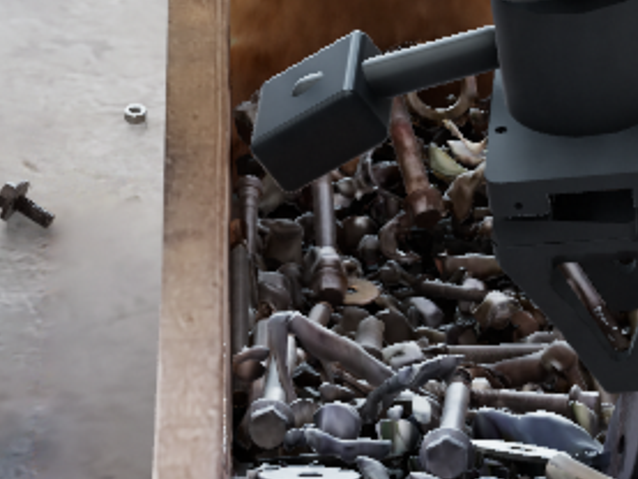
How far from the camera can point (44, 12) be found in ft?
7.200

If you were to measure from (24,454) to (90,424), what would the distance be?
0.034 metres

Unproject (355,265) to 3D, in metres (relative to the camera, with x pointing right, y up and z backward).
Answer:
(0.015, -0.011, -1.856)

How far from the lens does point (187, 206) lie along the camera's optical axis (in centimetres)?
170.9

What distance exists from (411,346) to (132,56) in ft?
1.531

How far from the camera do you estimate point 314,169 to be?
1416 millimetres

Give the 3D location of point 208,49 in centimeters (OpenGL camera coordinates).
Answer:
(-4.5, 7.7, -179.9)

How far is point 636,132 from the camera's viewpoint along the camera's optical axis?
138.9 cm

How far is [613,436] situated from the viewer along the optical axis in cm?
158.5

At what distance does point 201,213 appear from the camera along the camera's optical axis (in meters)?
1.705

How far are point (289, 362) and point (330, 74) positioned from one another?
0.303 metres

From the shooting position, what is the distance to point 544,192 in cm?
137.7

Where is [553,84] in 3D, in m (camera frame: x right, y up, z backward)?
(0.073, 0.049, -1.383)

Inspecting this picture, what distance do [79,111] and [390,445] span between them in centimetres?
54.8

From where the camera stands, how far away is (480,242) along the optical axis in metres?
1.889

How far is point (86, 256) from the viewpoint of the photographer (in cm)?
202.0
